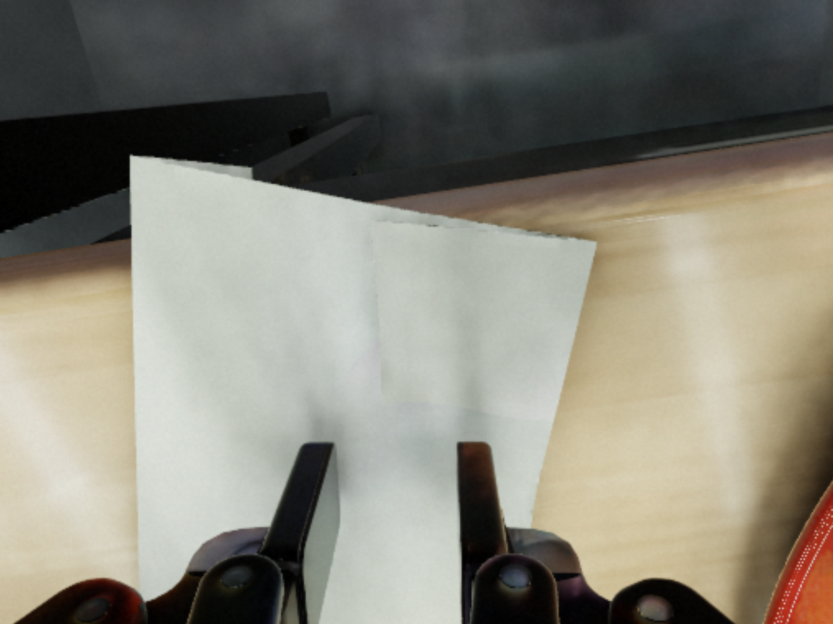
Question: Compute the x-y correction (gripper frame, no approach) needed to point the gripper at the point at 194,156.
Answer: Left 15.4 centimeters, up 3.4 centimeters.

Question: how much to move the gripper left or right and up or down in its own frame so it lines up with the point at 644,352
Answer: Right 5.5 centimeters, up 2.4 centimeters.

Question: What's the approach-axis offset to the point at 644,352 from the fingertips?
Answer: 1.4 centimeters.

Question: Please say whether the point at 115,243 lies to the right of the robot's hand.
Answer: No.

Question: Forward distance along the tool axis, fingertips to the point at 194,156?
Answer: 33.4 centimeters.

